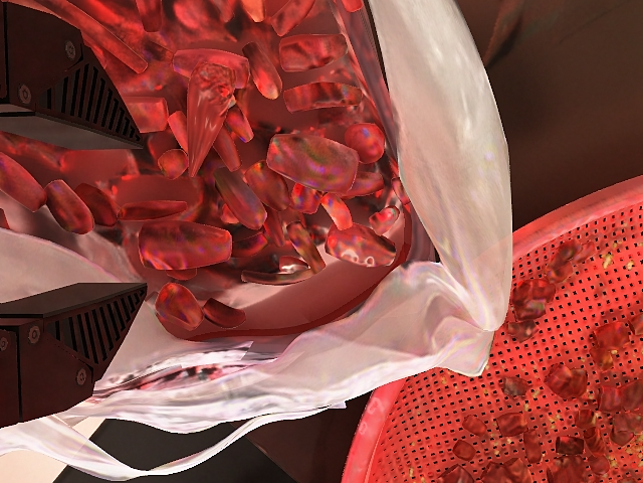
[request] The chili at (191,253) — depth?
(A) 19.2 inches (B) 9.7 inches (C) 75.9 inches (D) 38.2 inches
[reply] B
[request] In the tool frame, what's the up-or-down component of the offset to the red chili pepper at (202,101) from the tool axis?
(A) 2.1 inches up (B) 2.1 inches down
[reply] A
[request] does point (116,77) fall within 5 inches of gripper tips
(A) Yes (B) No
[reply] A
[request] Give the sideways, vertical and forward/back distances from the fingertips to the red perforated tray at (380,410).
(A) 4.2 inches to the right, 4.4 inches down, 4.2 inches forward (B) 4.2 inches to the right, 4.4 inches up, 4.2 inches forward (C) 4.2 inches to the left, 4.4 inches down, 4.2 inches forward (D) 4.2 inches to the left, 4.4 inches up, 4.2 inches forward
[reply] A
[request] fingers -> point (455,446): lateral, vertical, depth?
(A) 6.3 inches to the right, 6.2 inches up, 6.6 inches forward (B) 6.3 inches to the left, 6.2 inches up, 6.6 inches forward (C) 6.3 inches to the left, 6.2 inches down, 6.6 inches forward (D) 6.3 inches to the right, 6.2 inches down, 6.6 inches forward
[reply] D
[request] can u tell if the chili at (191,253) is left or right of gripper
(A) right (B) left
[reply] A
[request] In order to align with the red chili pepper at (202,101), should the arm translate left or right?
(A) left (B) right
[reply] B
[request] distance camera the red chili pepper at (202,101)
(A) 9.6 inches (B) 4.7 inches
[reply] A
